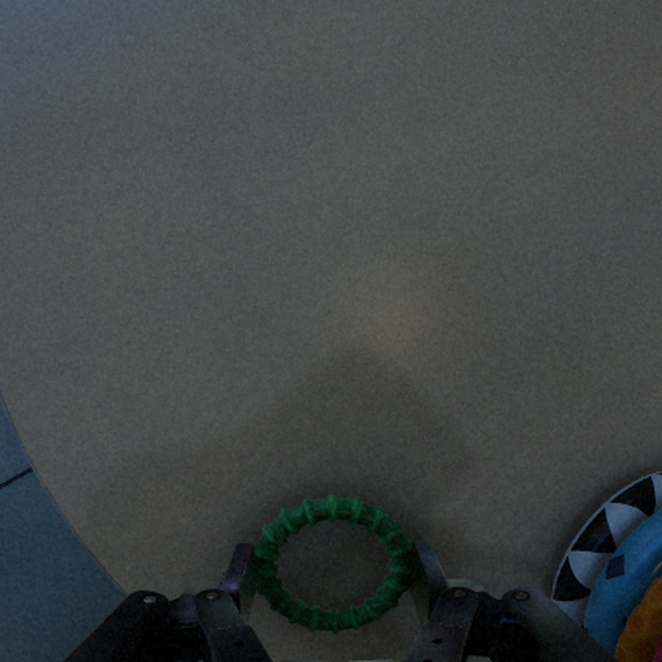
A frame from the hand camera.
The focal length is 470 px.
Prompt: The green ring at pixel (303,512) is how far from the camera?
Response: ~16.5 centimetres

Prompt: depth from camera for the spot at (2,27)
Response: ~17.2 centimetres

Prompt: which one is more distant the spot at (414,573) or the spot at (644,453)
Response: The spot at (644,453)

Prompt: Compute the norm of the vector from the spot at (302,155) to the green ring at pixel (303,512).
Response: ~13.8 centimetres

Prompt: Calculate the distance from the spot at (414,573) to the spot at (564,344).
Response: ~11.2 centimetres

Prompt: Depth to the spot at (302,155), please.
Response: ~18.0 centimetres

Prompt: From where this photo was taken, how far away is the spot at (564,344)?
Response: ~18.6 centimetres

